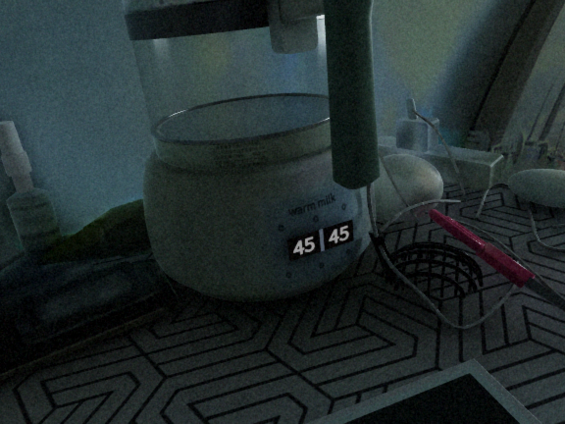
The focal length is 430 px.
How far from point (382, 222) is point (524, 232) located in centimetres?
11.8

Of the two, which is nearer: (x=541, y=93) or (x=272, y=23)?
(x=272, y=23)

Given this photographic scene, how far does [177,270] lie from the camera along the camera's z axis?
0.991 ft

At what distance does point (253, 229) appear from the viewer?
269 mm

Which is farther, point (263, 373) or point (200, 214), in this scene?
point (200, 214)

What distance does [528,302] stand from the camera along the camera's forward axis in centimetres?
27.8

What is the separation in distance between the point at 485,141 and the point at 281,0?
563 millimetres

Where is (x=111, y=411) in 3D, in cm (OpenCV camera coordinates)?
(-9.4, 10.9, 24.0)

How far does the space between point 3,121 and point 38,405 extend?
0.677ft

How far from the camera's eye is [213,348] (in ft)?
0.903

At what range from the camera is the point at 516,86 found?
691 millimetres

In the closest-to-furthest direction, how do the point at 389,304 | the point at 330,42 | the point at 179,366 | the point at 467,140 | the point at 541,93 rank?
the point at 330,42
the point at 179,366
the point at 389,304
the point at 467,140
the point at 541,93

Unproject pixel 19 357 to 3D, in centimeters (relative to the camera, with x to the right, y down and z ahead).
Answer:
(-16.5, 9.1, 27.6)

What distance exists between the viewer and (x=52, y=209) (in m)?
0.355

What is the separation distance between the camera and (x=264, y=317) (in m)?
0.297

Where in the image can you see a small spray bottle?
[37,209]

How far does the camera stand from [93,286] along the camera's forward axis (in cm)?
32.2

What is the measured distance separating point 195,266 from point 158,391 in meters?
0.078
